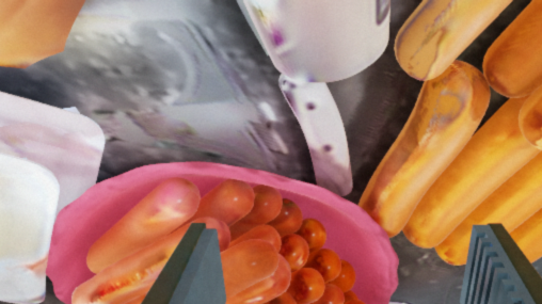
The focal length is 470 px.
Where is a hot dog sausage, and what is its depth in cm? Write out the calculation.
Pixel: (264, 259)
Endpoints: (235, 245), (256, 282)
Apparent span = √((256 − 235)² + (282 − 245)²) = 43 px
Real span ≈ 2.2 cm
Depth = focal length × real span / apparent span = 470 × 2.2 / 43 = 24.0 cm
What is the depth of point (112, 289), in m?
0.257
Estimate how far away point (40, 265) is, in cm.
27.5
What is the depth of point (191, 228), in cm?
11.2
